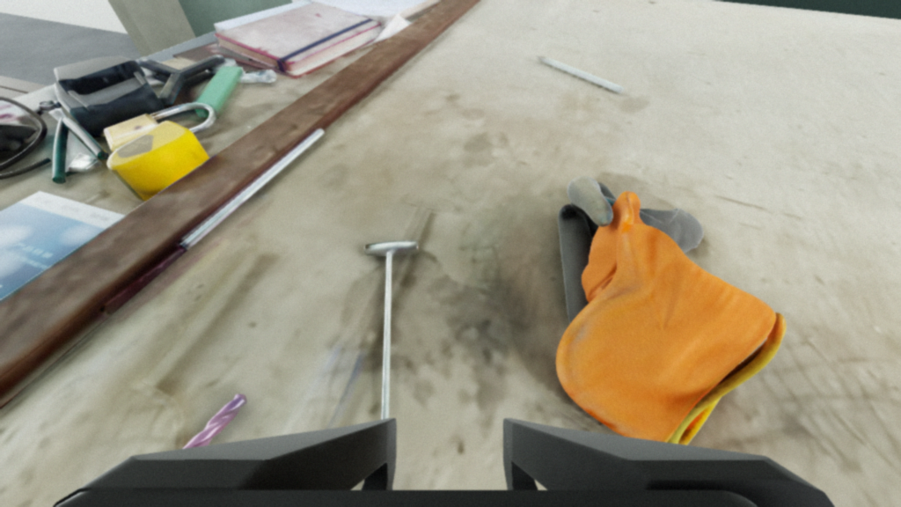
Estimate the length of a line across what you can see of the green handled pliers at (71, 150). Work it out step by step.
Actual span ≈ 4.7 cm
Opposite edges: (52, 170), (88, 133)
Span in pixels = √((88 − 52)² + (170 − 133)²) = 52 px
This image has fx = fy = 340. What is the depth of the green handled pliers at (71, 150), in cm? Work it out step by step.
Distance from the camera = focal length × actual span / span in pixels = 340 × 4.7 / 52 = 30.7 cm
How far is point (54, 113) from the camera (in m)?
0.362
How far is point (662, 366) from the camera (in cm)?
15.6
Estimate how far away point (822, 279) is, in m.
0.239
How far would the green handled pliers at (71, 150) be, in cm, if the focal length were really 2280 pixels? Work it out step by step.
Distance from the camera = focal length × actual span / span in pixels = 2280 × 4.7 / 52 = 206.1 cm
